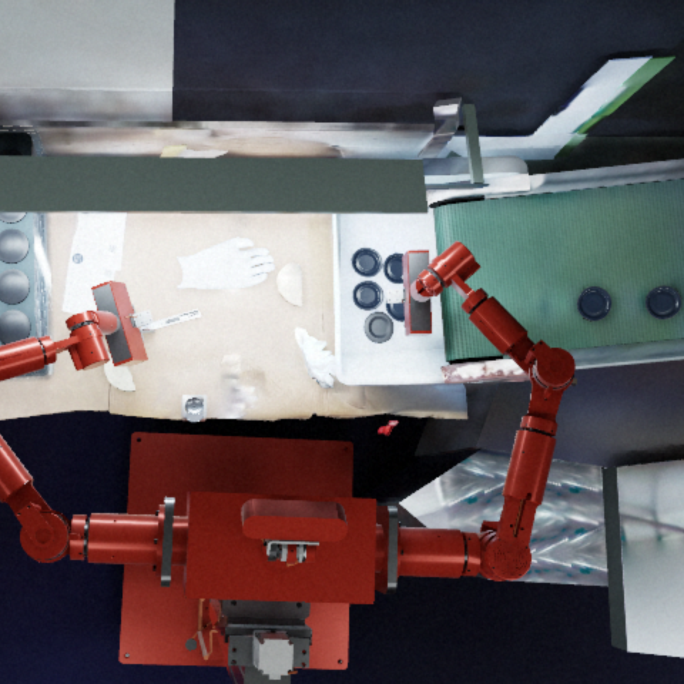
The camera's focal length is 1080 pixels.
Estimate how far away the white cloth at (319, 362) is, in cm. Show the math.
True size ≈ 11.4 cm
Opposite edges: (311, 336), (328, 387)
Size in pixels = √((328 - 311)² + (387 - 336)²) = 54 px
Depth = focal length × true size / size in pixels = 1080 × 11.4 / 54 = 228.0 cm
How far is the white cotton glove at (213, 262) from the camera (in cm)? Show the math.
True size ≈ 18.7 cm
Opposite edges: (179, 262), (267, 262)
Size in pixels = 267 - 179 = 88 px
Depth = focal length × true size / size in pixels = 1080 × 18.7 / 88 = 229.5 cm
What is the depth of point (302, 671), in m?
2.912
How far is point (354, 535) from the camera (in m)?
1.743
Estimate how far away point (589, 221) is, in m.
2.114
